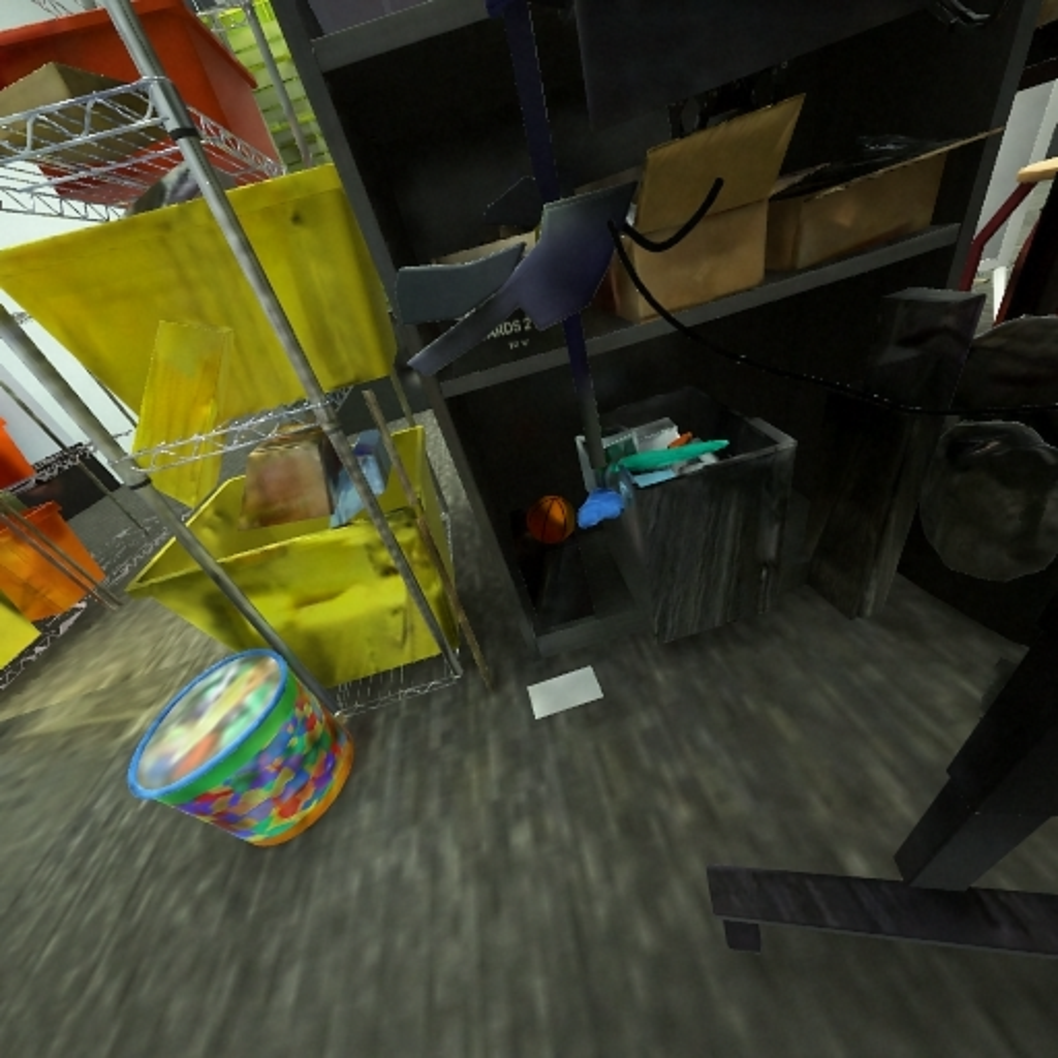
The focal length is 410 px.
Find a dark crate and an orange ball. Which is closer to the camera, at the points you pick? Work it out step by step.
Dark crate: pixel (703, 532), depth ≈ 77.2 cm
Orange ball: pixel (546, 521), depth ≈ 87.4 cm
Compare the depths: 77.2 < 87.4
Closer: dark crate
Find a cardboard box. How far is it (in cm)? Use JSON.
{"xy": [914, 199], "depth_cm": 65.7}
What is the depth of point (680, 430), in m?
1.079
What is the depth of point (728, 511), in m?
0.755
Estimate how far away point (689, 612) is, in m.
0.887
